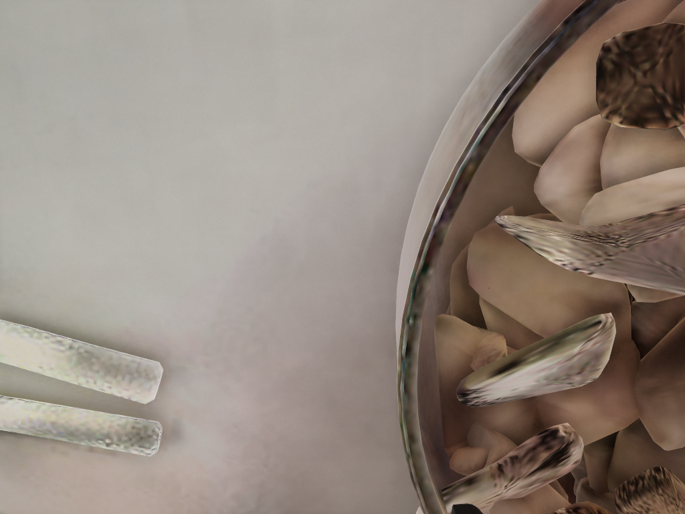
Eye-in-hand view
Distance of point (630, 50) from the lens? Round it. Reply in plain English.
By my estimate, point (630, 50) is 13 centimetres from the camera.

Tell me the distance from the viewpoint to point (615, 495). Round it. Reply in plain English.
The distance between the lens and point (615, 495) is 15 centimetres.

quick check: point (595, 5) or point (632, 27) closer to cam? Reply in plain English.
From the camera's viewpoint, the closer of point (595, 5) and point (632, 27) is point (595, 5).

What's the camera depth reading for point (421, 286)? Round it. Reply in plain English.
The depth of point (421, 286) is 14 centimetres.

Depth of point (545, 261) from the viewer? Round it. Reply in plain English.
The image puts point (545, 261) at a depth of 17 centimetres.

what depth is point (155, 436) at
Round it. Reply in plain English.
Point (155, 436) has a depth from the camera of 23 centimetres.

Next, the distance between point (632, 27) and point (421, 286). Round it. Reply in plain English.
The distance of point (632, 27) from point (421, 286) is about 6 centimetres.

